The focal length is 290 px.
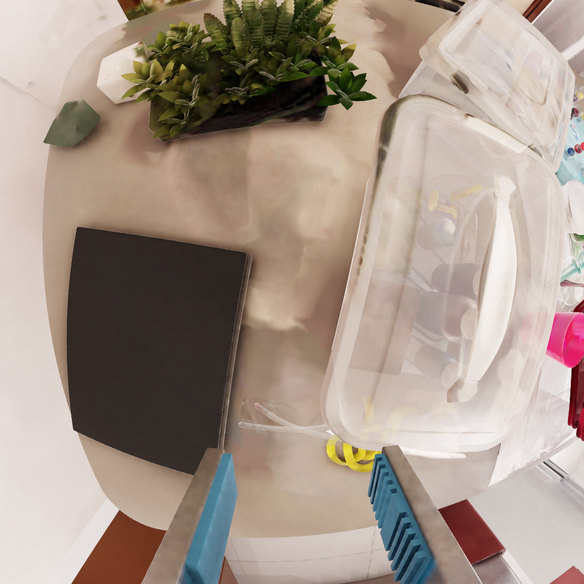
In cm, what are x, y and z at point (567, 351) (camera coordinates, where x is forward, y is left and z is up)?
(23.5, -34.8, -7.5)

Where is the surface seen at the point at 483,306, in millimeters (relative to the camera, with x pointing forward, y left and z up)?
(152, -121, -9)

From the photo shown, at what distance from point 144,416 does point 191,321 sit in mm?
131

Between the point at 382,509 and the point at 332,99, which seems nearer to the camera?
the point at 382,509

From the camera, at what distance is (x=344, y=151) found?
0.274 meters

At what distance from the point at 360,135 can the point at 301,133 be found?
64 mm

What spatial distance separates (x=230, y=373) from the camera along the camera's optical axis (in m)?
0.277

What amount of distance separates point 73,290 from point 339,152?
33.3 centimetres

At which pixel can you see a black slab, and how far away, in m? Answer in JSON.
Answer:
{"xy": [126, 361], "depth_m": 0.266}

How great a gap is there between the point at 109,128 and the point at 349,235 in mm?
322

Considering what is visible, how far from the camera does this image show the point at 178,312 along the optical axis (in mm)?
263

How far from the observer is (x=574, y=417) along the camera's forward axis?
25.6cm

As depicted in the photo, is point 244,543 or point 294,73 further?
point 244,543

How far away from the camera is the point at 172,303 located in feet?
0.862

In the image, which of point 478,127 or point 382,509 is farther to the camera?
point 478,127

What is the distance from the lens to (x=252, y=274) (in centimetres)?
28.2

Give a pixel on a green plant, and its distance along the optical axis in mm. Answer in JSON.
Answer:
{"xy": [282, 43], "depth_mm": 198}

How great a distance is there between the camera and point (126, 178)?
0.271 m

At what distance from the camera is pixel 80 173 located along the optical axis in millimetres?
268
